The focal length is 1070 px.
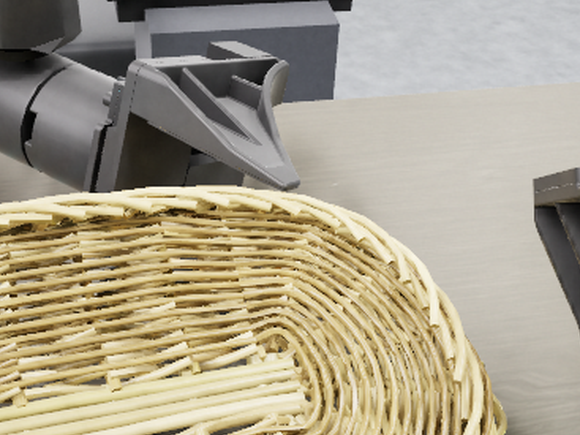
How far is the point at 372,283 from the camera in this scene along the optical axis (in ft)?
1.319

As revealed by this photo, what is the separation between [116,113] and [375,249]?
0.431ft

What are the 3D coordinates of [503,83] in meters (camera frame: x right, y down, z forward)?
(0.442, -0.278, 2.210)

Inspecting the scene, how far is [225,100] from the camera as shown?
48.7 cm

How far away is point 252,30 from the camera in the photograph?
31.01 inches

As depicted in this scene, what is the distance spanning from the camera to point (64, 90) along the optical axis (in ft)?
1.658

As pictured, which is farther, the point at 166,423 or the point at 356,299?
the point at 356,299

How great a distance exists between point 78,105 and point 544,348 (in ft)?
0.840

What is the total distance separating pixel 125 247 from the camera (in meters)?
0.395

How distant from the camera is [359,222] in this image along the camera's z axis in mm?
412

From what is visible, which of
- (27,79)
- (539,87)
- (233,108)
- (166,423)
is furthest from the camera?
(539,87)

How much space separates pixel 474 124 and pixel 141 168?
0.296m

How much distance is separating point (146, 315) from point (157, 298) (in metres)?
0.012

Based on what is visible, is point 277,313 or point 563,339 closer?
point 277,313

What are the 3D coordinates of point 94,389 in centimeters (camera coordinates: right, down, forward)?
(-6.6, 5.8, 36.5)

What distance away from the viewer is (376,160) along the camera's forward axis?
65.7 centimetres

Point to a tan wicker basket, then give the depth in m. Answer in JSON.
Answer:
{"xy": [43, 230], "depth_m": 0.396}

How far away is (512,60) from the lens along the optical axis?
2.287 m
